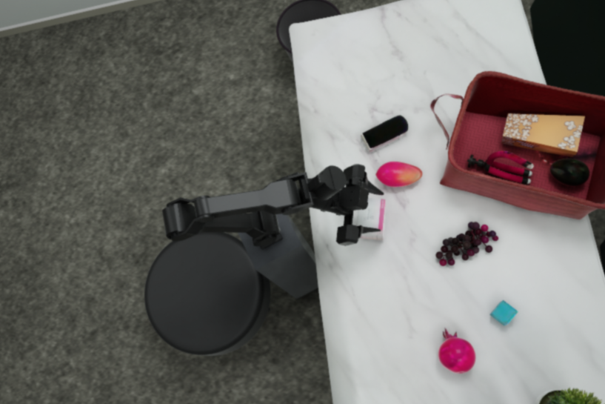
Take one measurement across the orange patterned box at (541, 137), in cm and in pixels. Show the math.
Physical size ≈ 9.3 cm
Endpoints: (539, 151), (545, 114)
Apparent size = sqrt((545 - 539)^2 + (151 - 114)^2) = 37 px
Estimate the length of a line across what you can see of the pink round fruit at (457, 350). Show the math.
Physical size ≈ 7.8 cm
Endpoints: (451, 371), (461, 338)
Apparent size = sqrt((461 - 451)^2 + (371 - 338)^2) = 34 px
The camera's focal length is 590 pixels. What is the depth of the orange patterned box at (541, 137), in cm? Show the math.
Distance from the camera = focal length * physical size / apparent size = 590 * 9.3 / 37 = 148.3 cm
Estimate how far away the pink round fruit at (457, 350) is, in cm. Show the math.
Distance from the camera = focal length * physical size / apparent size = 590 * 7.8 / 34 = 135.4 cm
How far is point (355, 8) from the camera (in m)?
2.549
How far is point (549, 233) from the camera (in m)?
1.452
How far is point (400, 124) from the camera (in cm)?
158.2
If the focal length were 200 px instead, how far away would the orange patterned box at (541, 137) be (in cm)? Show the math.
Distance from the camera = focal length * physical size / apparent size = 200 * 9.3 / 37 = 50.3 cm
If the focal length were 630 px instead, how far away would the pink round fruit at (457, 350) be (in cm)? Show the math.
Distance from the camera = focal length * physical size / apparent size = 630 * 7.8 / 34 = 144.5 cm
